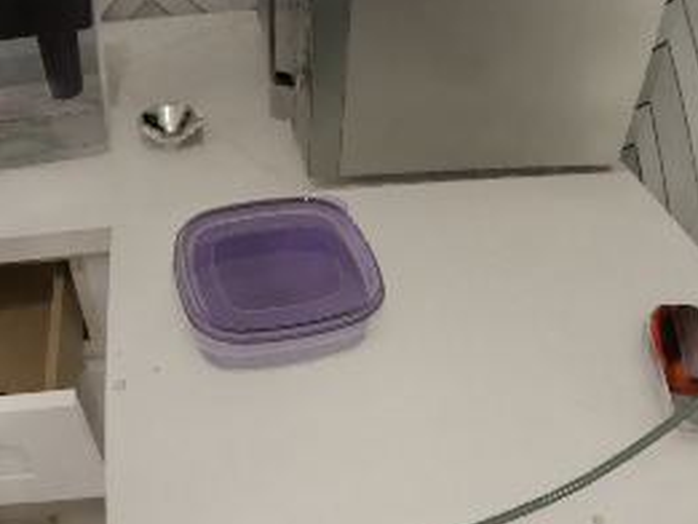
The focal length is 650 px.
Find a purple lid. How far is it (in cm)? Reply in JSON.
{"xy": [268, 284], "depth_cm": 52.8}
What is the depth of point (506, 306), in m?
0.604
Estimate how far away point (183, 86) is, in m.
0.929
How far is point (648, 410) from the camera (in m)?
0.508
